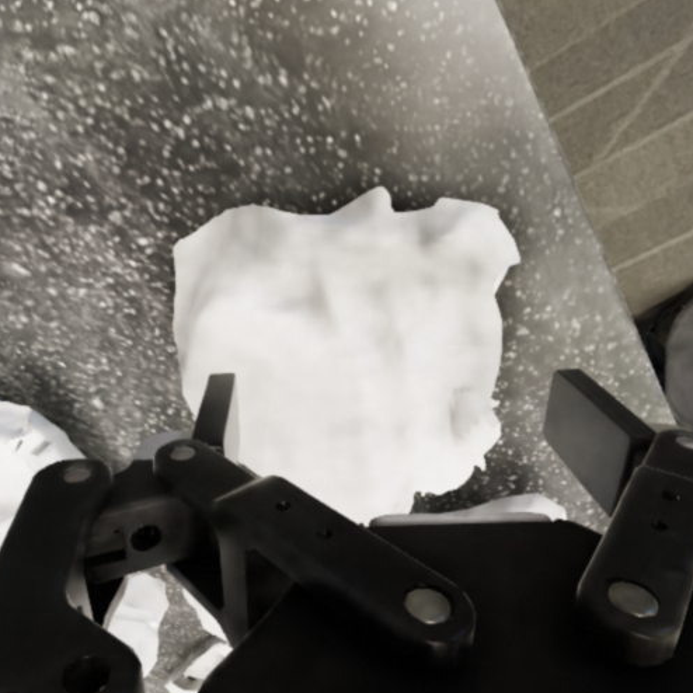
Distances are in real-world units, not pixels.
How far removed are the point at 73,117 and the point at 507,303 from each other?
0.156 m

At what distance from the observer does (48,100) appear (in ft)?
0.589

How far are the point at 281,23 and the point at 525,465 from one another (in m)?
0.188

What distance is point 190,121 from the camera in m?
0.183

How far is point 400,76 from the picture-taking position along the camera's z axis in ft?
0.578

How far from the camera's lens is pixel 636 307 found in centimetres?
117.8

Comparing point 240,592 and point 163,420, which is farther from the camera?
point 163,420

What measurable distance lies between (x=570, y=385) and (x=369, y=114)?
98 mm

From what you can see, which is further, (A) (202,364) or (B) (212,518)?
(A) (202,364)

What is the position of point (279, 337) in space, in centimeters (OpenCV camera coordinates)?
(-2.1, -0.3, 18.1)

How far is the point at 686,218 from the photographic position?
42.75 inches

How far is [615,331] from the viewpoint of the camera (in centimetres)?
21.8

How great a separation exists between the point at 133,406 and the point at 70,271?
0.204ft

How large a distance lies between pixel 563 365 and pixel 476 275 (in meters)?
0.062

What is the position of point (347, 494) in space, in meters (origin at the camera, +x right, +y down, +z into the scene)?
(0.000, 0.050, 0.197)

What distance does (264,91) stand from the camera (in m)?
0.178

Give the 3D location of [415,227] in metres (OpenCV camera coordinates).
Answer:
(0.020, -0.034, 0.176)

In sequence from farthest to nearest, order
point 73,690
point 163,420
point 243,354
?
point 163,420 > point 243,354 > point 73,690

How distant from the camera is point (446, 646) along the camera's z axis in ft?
0.225

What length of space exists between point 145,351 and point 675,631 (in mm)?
197

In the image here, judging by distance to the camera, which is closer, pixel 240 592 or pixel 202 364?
pixel 240 592

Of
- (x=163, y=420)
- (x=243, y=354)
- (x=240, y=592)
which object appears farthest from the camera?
(x=163, y=420)

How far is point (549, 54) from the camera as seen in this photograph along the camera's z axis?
95.4 cm
